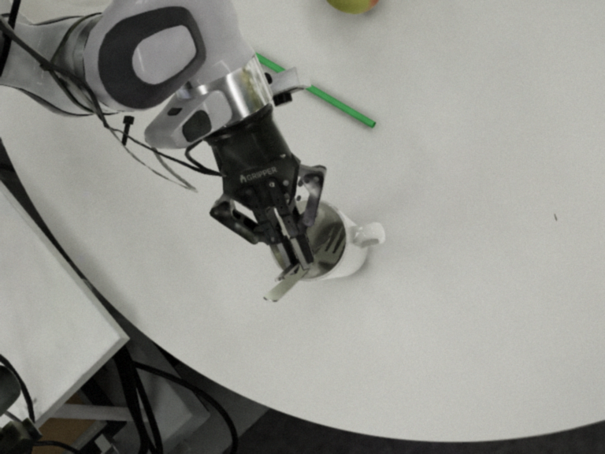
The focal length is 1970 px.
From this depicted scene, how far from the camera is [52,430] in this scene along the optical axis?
8.022 feet

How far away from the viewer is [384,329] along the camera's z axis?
7.014ft

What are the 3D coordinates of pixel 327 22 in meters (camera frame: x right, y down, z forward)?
(0.028, -0.228, 2.195)

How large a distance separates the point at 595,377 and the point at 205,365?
1.440ft

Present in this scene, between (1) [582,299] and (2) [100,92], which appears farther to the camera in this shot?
(1) [582,299]

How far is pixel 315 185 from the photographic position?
6.415 feet

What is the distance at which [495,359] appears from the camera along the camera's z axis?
2093 millimetres

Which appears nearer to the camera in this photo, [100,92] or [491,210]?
[100,92]

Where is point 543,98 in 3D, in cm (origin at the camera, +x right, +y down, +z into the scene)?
(25.7, -13.8, 210.4)

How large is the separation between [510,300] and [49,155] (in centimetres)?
57.7

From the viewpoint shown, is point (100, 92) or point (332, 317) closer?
point (100, 92)

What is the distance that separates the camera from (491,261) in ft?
6.908

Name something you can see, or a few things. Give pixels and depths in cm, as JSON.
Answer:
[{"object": "fork", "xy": [281, 292], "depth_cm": 201.8}, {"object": "green straw", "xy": [314, 90], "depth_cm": 218.3}]

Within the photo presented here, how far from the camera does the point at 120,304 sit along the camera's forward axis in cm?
224.5

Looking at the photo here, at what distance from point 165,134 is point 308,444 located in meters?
1.112

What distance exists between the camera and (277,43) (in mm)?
2212

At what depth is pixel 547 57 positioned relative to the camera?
2107 mm

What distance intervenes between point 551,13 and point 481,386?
1.331 feet
